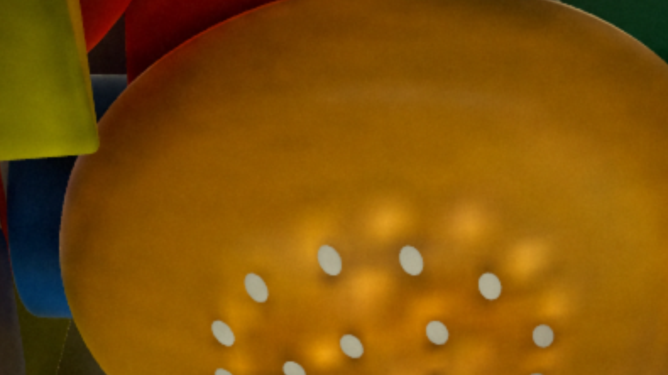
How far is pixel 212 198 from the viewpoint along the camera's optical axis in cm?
11.4

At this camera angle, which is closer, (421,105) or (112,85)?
(421,105)

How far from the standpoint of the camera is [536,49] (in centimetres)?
11.1

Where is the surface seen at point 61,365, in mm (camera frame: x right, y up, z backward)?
(-38, -25, -179)

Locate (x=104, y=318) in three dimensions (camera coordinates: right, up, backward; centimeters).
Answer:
(-2.3, -1.3, -12.8)

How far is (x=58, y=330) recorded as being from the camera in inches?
6.82

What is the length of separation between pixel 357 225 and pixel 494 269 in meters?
0.014

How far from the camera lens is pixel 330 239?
11.4 centimetres

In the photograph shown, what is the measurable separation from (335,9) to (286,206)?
0.018 m

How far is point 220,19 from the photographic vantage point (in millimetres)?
122

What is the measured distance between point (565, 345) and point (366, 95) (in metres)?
0.034

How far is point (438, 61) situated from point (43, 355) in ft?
0.268

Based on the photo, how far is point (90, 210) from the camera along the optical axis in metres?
0.122

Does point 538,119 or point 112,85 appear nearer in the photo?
point 538,119

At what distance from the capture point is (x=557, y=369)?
0.127 m

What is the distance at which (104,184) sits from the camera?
0.120 meters
